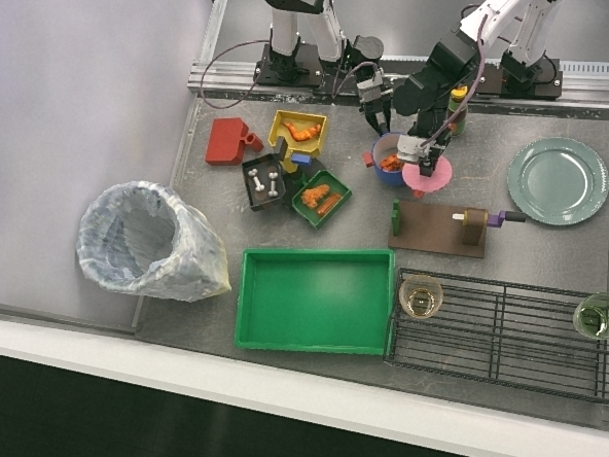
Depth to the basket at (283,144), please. Depth: 1.15 m.
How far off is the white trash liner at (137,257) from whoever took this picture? About 1.29 m from the camera.
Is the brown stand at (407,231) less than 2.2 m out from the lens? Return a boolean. true
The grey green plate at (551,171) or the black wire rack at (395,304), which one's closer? It looks like the black wire rack is nearer.
